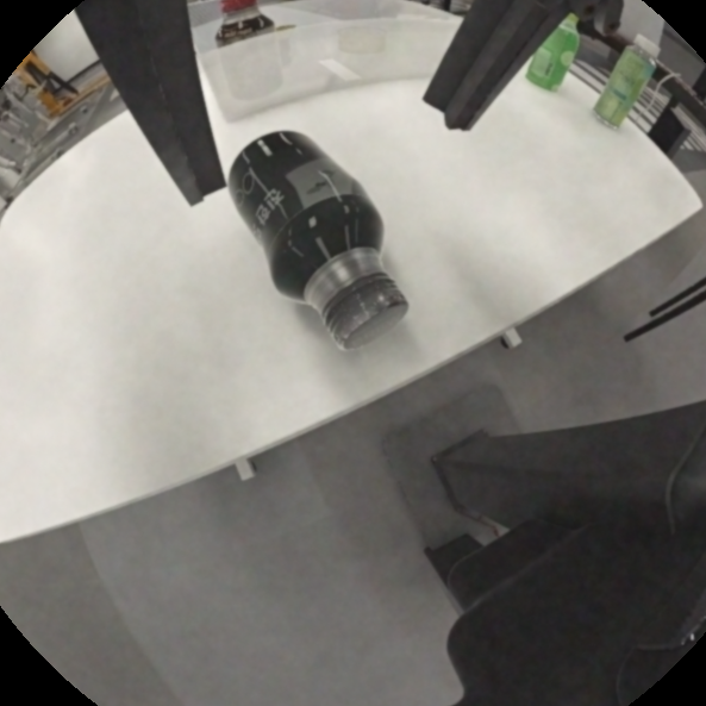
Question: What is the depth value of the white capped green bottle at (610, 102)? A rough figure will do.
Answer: About 0.24 meters from the camera.

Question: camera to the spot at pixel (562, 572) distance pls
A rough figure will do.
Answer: Depth: 0.18 meters.

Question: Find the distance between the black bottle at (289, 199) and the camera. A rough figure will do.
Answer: Roughly 0.13 meters from the viewpoint.

